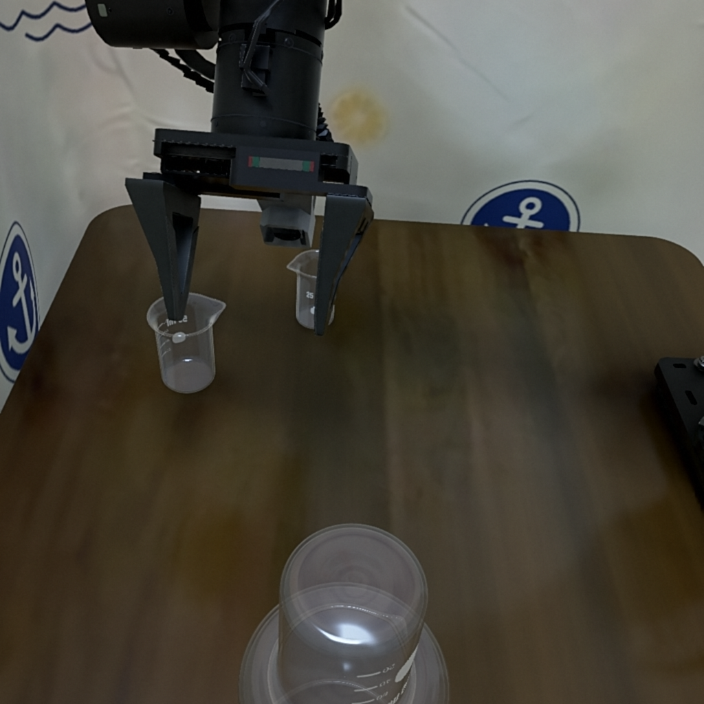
**Question:** Give me the range from the camera to the small clear glass beaker at pixel 180,346. In centimetres, please.
**Answer:** ~53.9 centimeters

**Question:** How much distance lies between the small clear glass beaker at pixel 180,346 and point 696,573, point to point? In centimetres, please.
**Answer:** ~38.3 centimeters

**Question:** How far away from the viewer does point 281,335 sit? In centimetres, please.
**Answer:** ~63.2 centimeters

**Question:** Which one is less deep in the scene, point 585,643 or point 458,231?
**Answer:** point 585,643

**Question:** depth of point 45,332
In centimetres, please.
**Answer:** ~61.4 centimeters

